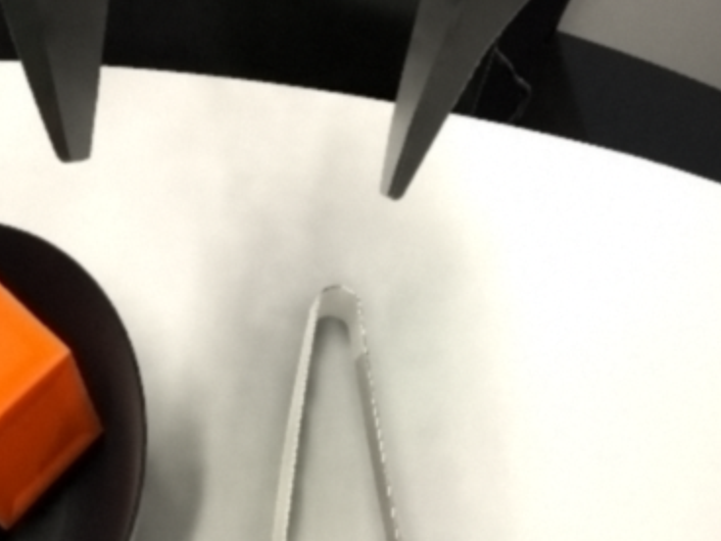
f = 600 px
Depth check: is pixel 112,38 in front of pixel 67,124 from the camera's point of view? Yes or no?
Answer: no
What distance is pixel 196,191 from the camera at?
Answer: roughly 312 millimetres
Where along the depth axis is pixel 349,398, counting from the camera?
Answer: roughly 255 millimetres
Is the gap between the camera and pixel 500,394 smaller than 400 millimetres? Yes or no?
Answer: yes
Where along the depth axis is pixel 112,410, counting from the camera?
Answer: roughly 207 millimetres
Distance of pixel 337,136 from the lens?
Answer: roughly 356 millimetres
